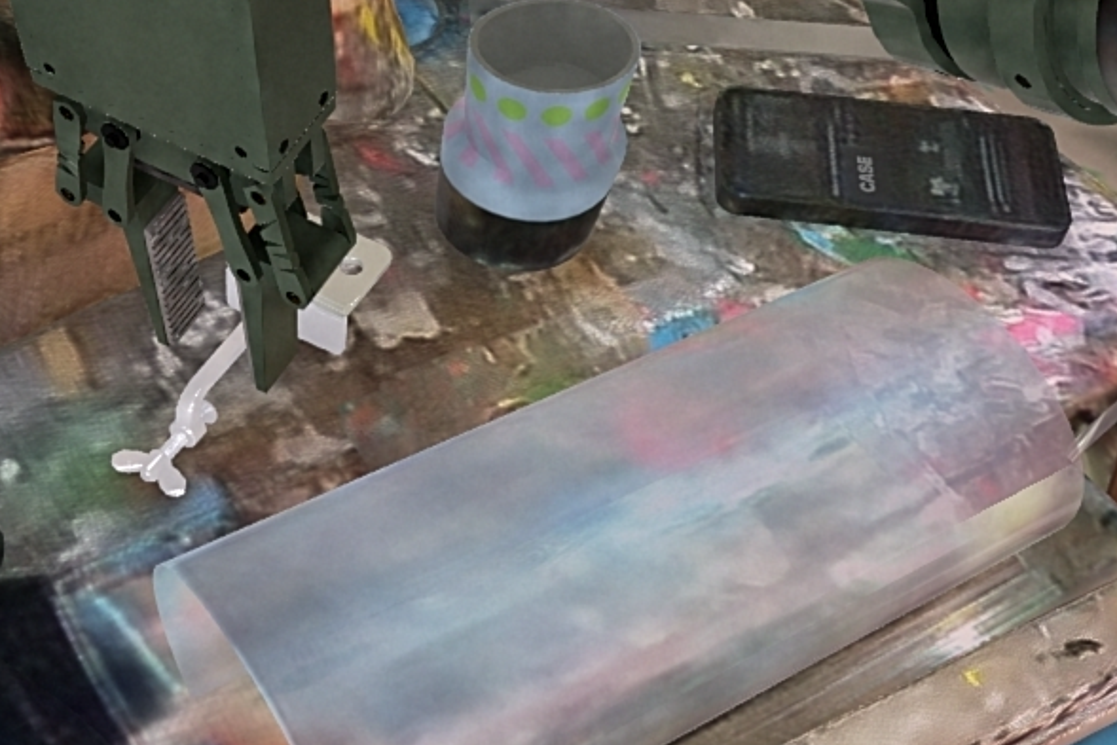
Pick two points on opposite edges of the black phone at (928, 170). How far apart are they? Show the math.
True size ≈ 16.3 cm
Edge pixels: (713, 147), (1065, 185)
Apparent size = √((1065 - 713)² + (185 - 147)²) = 354 px
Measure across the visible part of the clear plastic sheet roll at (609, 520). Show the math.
True size ≈ 12.5 cm
Edge pixels: (542, 398), (716, 716)
Apparent size = √((716 - 542)² + (716 - 398)²) = 362 px
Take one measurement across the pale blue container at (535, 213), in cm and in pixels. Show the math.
True size ≈ 7.7 cm
Edge pixels: (445, 121), (625, 147)
Apparent size = √((625 - 445)² + (147 - 121)²) = 182 px
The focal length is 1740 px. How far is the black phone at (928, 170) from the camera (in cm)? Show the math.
Depth = focal length · true size / apparent size = 1740 · 16.3 / 354 = 80.1 cm
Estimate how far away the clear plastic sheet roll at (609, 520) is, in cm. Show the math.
Depth = focal length · true size / apparent size = 1740 · 12.5 / 362 = 60.1 cm
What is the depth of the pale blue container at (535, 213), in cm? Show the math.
Depth = focal length · true size / apparent size = 1740 · 7.7 / 182 = 73.6 cm
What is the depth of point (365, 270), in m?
0.710
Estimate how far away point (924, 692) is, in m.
0.583
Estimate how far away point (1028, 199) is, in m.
0.793
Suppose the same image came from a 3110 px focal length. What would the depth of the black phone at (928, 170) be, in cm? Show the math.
Depth = focal length · true size / apparent size = 3110 · 16.3 / 354 = 143.2 cm
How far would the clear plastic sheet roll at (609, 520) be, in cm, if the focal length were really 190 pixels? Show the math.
Depth = focal length · true size / apparent size = 190 · 12.5 / 362 = 6.6 cm
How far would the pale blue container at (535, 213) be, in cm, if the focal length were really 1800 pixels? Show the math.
Depth = focal length · true size / apparent size = 1800 · 7.7 / 182 = 76.2 cm
